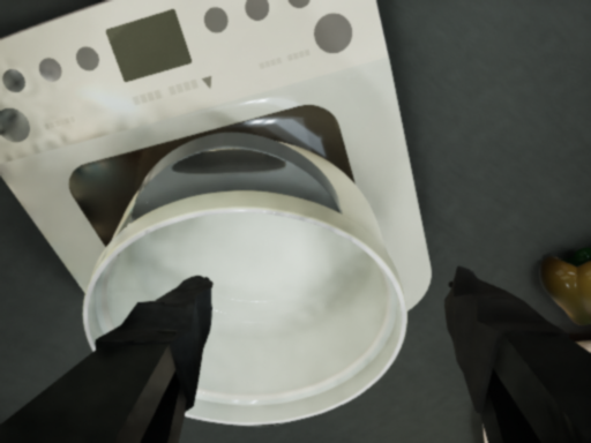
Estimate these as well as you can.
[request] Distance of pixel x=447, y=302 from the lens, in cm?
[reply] 14 cm
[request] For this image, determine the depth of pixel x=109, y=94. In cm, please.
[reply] 22 cm
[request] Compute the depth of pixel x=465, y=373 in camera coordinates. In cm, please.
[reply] 13 cm
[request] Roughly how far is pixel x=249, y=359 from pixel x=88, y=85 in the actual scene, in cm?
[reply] 13 cm
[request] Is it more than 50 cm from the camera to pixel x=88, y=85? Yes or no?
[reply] no
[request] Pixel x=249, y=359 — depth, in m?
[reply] 0.27 m
